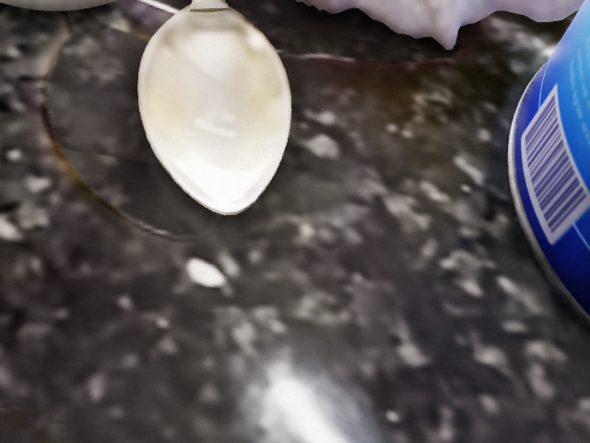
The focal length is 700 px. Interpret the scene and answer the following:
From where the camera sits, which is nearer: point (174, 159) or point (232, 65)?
point (174, 159)

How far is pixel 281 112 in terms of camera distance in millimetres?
188

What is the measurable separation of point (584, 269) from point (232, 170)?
9.0cm

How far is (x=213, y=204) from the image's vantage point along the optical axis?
0.17 m

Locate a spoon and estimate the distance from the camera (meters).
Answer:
[233,91], 0.197 meters

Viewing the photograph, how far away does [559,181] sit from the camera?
0.17 metres

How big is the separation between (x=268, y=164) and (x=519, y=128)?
0.241 feet

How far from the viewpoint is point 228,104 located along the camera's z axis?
0.20 meters

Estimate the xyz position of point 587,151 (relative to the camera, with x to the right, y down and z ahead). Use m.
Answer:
(0.066, -0.016, 0.156)

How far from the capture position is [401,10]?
0.21 metres

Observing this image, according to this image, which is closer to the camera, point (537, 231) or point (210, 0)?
point (537, 231)

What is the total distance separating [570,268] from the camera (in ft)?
0.57

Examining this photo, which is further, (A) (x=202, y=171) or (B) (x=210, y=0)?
(B) (x=210, y=0)

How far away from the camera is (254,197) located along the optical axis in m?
0.17

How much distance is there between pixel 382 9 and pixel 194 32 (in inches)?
2.22

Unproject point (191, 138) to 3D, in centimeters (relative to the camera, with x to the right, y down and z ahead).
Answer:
(-2.8, -2.2, 18.6)

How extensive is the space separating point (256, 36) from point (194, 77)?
2.2 centimetres

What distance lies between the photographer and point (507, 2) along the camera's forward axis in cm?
20.0
